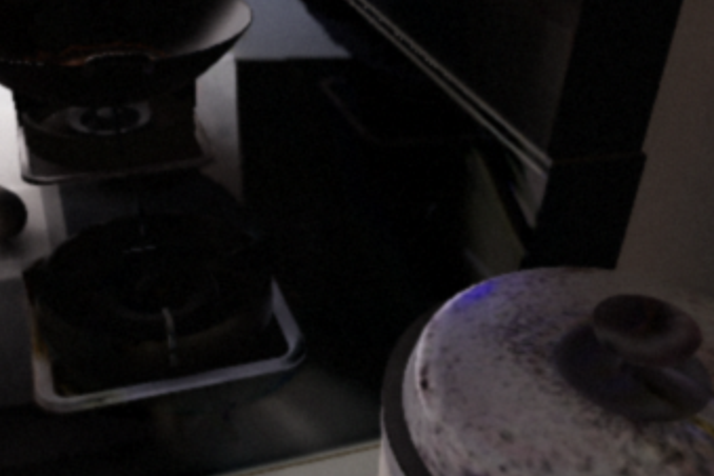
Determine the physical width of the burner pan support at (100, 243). Approximately 23.8 cm.
